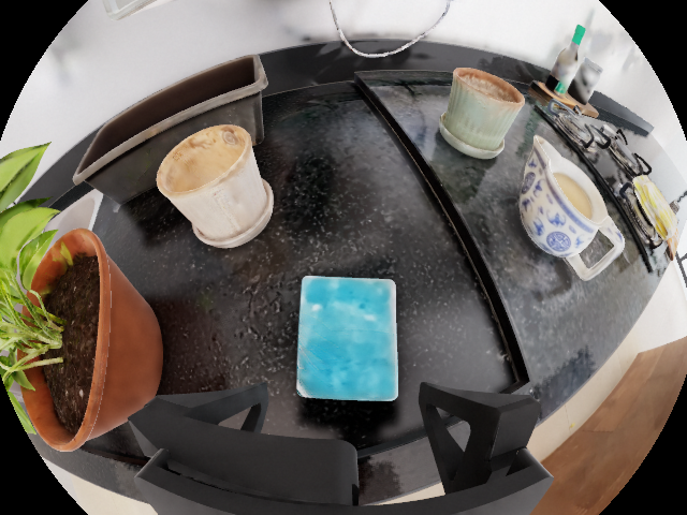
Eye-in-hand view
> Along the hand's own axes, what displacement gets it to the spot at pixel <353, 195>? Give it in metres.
right 0.012 meters; up 0.147 meters; forward 0.159 meters
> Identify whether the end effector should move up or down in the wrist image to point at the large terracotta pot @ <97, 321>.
up
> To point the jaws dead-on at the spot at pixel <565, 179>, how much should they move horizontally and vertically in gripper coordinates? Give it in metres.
right 0.260 meters; up 0.169 meters
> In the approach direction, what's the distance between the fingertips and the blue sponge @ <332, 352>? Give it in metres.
0.056 meters
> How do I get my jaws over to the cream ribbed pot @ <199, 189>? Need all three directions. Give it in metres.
left 0.114 meters; up 0.132 meters; forward 0.044 meters
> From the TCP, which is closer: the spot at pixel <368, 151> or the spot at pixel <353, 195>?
the spot at pixel <353, 195>
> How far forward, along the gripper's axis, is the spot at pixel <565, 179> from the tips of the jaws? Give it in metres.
0.077 meters
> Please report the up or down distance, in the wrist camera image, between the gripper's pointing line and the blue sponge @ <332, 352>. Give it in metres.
up 0.004 meters
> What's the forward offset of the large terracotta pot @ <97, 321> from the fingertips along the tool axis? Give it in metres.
0.009 meters
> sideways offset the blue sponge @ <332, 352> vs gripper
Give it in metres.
left 0.009 meters
